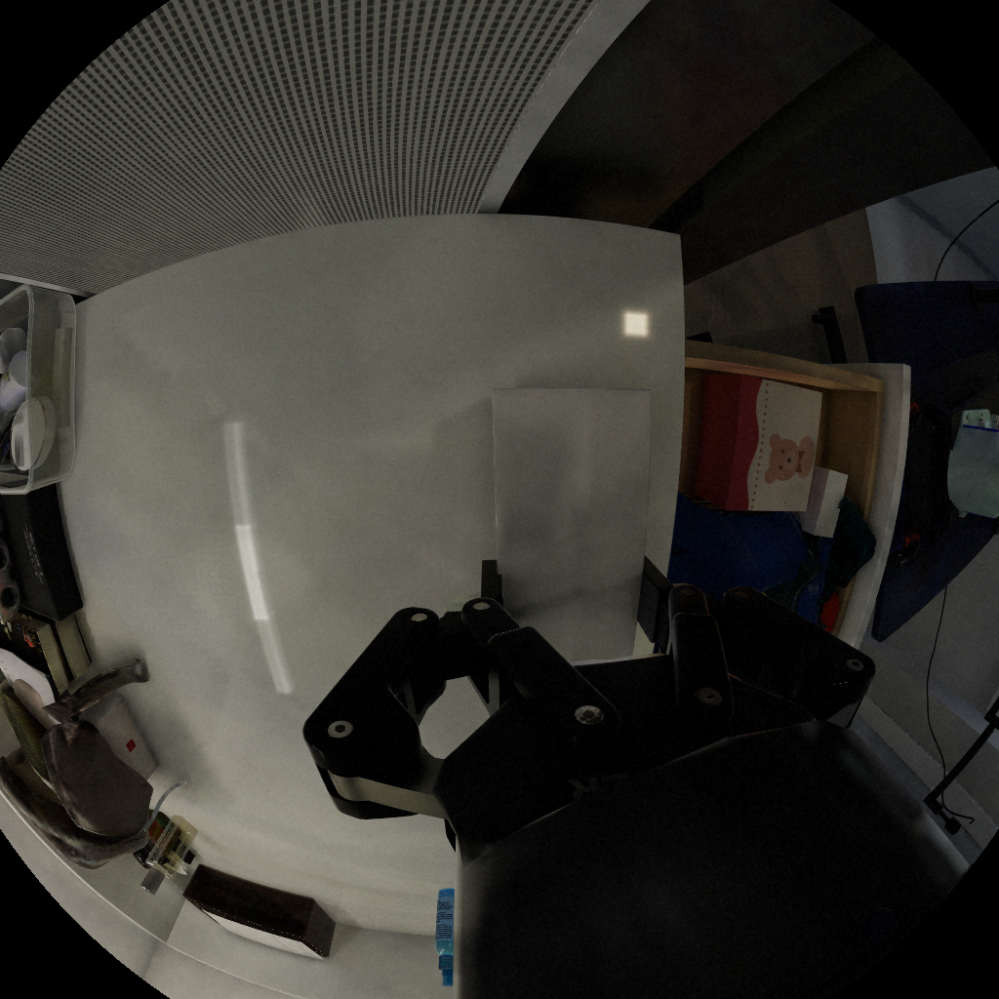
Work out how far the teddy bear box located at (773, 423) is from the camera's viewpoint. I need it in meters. roughly 0.334 m
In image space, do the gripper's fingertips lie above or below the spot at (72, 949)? above
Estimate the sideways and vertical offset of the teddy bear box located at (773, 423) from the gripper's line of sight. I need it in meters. 0.244 m right, then 0.063 m up
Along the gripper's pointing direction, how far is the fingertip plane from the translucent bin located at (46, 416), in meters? roughly 0.014 m
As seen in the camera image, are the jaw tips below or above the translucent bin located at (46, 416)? below
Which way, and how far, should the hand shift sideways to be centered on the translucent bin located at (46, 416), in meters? 0.336 m left
